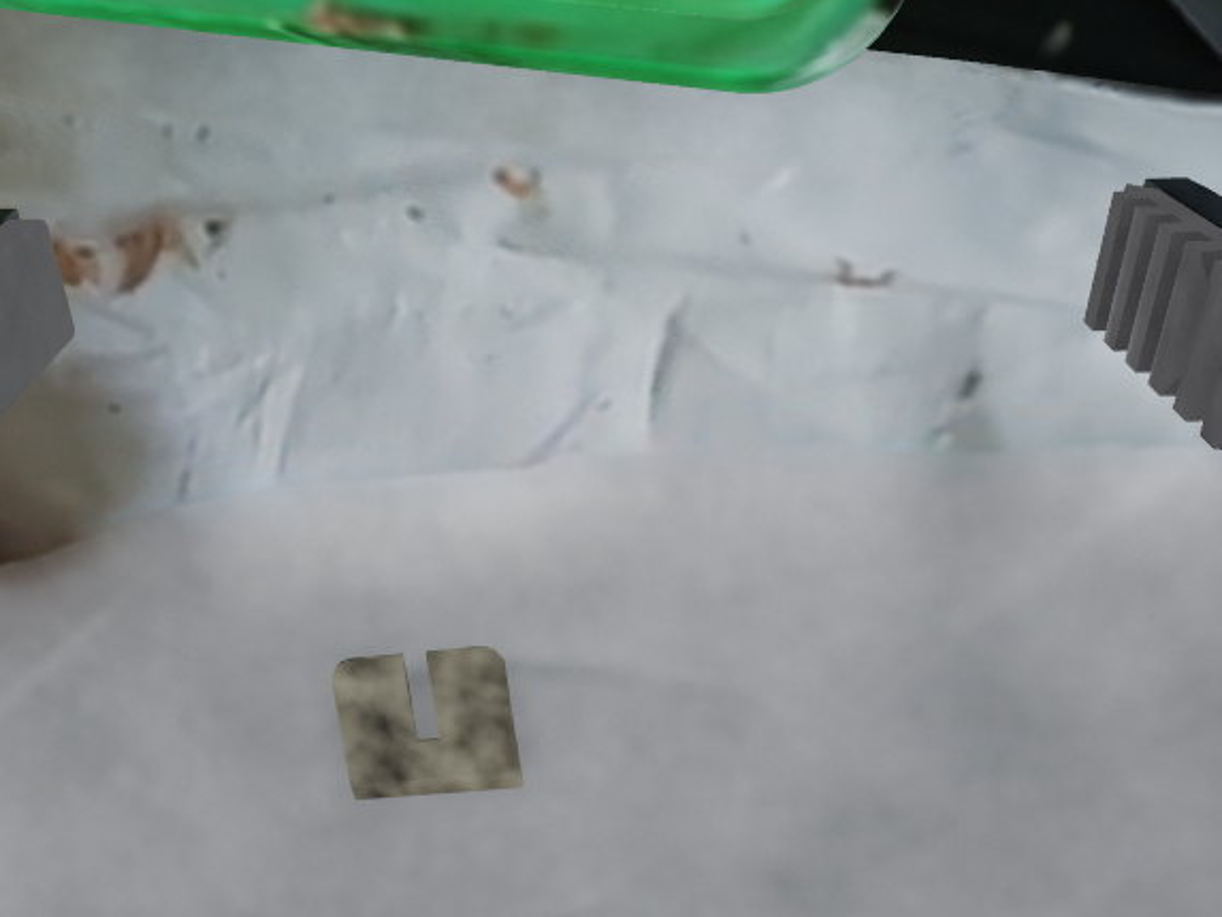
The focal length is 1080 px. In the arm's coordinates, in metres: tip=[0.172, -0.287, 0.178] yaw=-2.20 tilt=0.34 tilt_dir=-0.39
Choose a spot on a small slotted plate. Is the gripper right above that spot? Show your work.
Small slotted plate: pixel (359, 687)
Where the gripper would land: (626, 235)
Error right in the picture ≈ -0.067 m
Error up in the picture ≈ -0.110 m
Picture right, in the arm's axes = (cos(yaw), sin(yaw)) = (cos(-2.20), sin(-2.20)) = (-0.589, -0.808)
Picture up, in the arm's axes = (-sin(yaw), cos(yaw)) = (0.808, -0.589)
Move = error right · picture right + error up · picture up = -0.067 · (-0.589, -0.808) + (-0.110) · (0.808, -0.589) = (-0.049, 0.119) m
Goal = tip + move = (0.172, -0.287) + (-0.049, 0.119) = (0.123, -0.168) m
Length of the move = √((-0.049)² + 0.119²) = 0.129 m
Lined up (within 0.02 m)? 0.129 ≥ 0.02, so no
